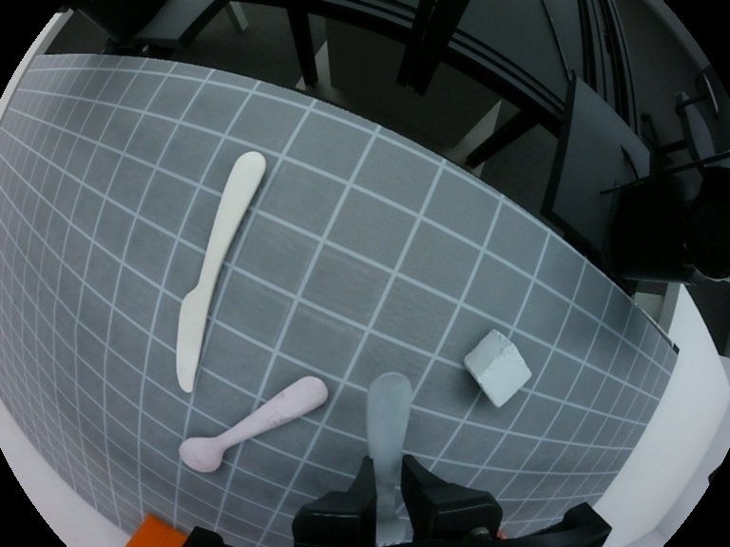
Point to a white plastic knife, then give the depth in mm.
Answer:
[248, 174], 154 mm

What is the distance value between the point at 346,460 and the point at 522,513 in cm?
22.5

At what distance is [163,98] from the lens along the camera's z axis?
0.152 m

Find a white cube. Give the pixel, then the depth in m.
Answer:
(508, 377), 0.146 m

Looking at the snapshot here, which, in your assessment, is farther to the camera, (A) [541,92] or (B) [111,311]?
(A) [541,92]

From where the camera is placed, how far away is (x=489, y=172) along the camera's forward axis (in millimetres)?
960

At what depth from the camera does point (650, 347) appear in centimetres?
18.9

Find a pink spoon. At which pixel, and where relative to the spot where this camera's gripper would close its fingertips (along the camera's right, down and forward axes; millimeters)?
(283,405), offset (-64, -20, 36)

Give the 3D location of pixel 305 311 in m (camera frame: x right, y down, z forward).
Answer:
(-0.036, 0.023, 0.167)

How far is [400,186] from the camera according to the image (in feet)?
0.545

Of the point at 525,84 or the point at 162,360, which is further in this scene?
the point at 525,84

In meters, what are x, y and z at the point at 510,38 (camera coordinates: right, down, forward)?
(0.180, -0.290, 0.222)

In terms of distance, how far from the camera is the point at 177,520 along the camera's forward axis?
0.170 m

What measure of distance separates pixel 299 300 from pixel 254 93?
0.487 ft

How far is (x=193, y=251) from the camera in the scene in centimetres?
16.1

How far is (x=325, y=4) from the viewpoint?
0.713 ft

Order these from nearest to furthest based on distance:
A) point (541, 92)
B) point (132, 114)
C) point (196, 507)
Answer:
point (132, 114)
point (196, 507)
point (541, 92)

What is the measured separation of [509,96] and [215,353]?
15.36 inches

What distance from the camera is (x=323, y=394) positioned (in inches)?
6.47

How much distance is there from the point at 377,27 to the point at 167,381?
413 mm
